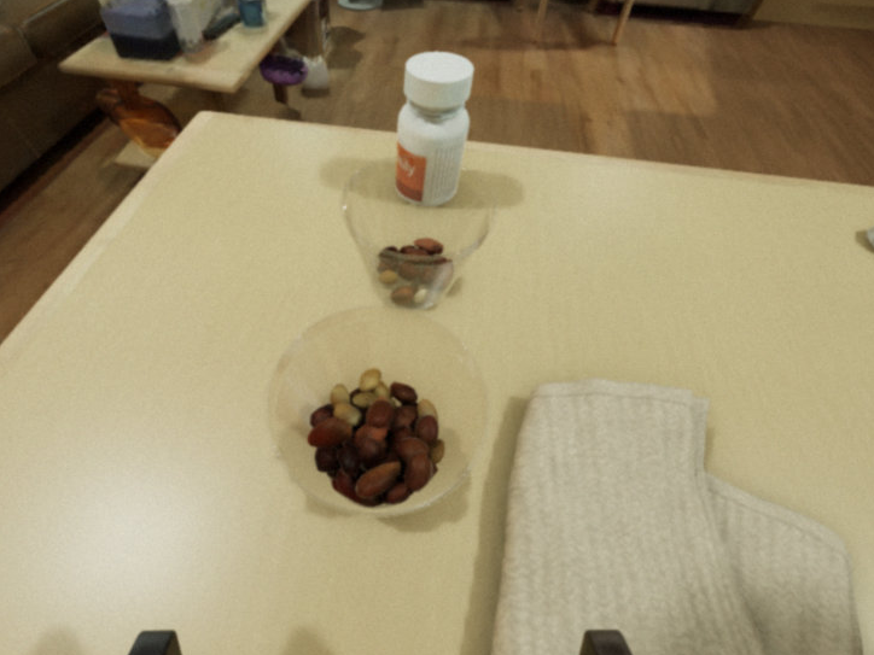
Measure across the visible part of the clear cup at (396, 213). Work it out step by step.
Real size ~ 8.6 cm
Edge pixels: (349, 179), (466, 264)
Size in the image = sqrt((466 - 349)**2 + (264 - 179)**2) = 145 px
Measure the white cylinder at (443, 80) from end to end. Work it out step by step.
Real size ~ 4.3 cm
Edge pixels: (404, 76), (471, 83)
Size in the image = sqrt((471 - 404)**2 + (83 - 76)**2) = 67 px
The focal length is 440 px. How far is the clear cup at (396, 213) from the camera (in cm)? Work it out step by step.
Depth = focal length * real size / size in the image = 440 * 8.6 / 145 = 26.1 cm
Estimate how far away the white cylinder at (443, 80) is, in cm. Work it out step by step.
Depth = focal length * real size / size in the image = 440 * 4.3 / 67 = 28.2 cm
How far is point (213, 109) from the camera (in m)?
1.409
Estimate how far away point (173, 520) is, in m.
0.205
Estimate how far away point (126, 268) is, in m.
0.303
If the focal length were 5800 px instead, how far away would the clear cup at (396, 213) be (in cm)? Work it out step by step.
Depth = focal length * real size / size in the image = 5800 * 8.6 / 145 = 344.0 cm
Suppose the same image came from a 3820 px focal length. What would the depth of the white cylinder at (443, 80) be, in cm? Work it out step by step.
Depth = focal length * real size / size in the image = 3820 * 4.3 / 67 = 245.2 cm
